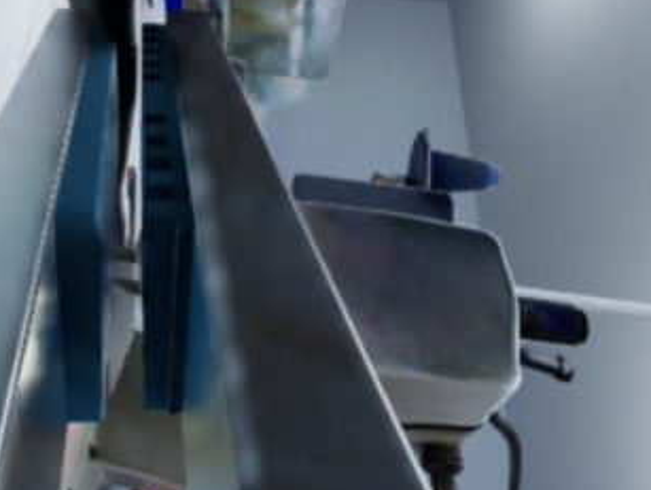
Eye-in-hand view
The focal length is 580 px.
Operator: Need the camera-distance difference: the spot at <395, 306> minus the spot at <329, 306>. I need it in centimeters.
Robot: 22.0 cm.
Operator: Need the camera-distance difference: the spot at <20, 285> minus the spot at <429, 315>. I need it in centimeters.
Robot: -22.6 cm.
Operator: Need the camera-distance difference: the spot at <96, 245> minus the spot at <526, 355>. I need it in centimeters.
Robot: -23.6 cm.
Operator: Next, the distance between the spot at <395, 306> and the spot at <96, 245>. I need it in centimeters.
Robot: 22.1 cm.
